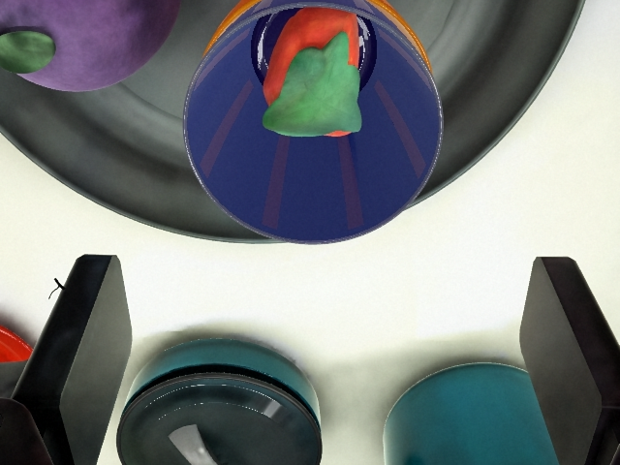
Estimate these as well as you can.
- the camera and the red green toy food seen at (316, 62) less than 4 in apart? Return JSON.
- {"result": false}
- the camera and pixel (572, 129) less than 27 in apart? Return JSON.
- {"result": true}
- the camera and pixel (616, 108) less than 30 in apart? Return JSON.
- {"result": true}
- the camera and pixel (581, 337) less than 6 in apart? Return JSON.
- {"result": true}
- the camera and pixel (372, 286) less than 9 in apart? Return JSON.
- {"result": false}
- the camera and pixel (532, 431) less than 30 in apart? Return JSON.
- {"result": true}
